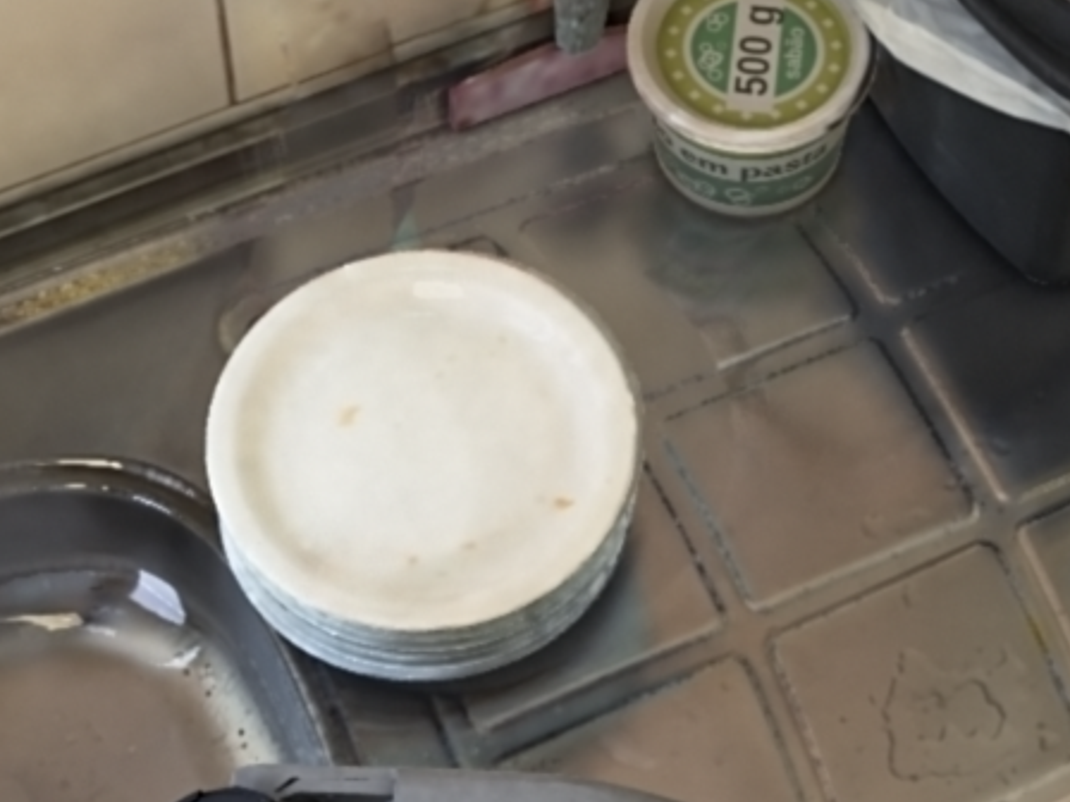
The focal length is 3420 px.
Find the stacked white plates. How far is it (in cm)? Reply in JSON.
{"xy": [376, 459], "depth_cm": 157.4}
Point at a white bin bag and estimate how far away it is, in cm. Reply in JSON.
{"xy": [906, 5], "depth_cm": 164.8}
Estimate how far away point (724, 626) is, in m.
1.65
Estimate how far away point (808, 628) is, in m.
1.65
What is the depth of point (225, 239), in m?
1.76
